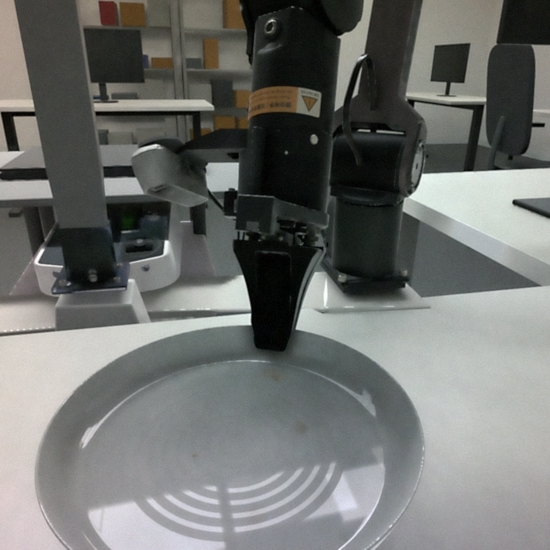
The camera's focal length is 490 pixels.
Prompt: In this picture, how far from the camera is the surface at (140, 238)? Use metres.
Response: around 0.698 metres

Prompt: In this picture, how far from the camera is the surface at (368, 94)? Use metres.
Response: around 0.484 metres

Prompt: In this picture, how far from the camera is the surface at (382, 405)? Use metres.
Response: around 0.274 metres

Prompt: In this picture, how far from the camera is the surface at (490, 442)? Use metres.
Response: around 0.331 metres

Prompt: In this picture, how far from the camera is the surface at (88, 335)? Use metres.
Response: around 0.455 metres

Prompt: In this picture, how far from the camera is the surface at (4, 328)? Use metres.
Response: around 0.588 metres

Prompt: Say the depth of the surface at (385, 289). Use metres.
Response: around 0.547 metres

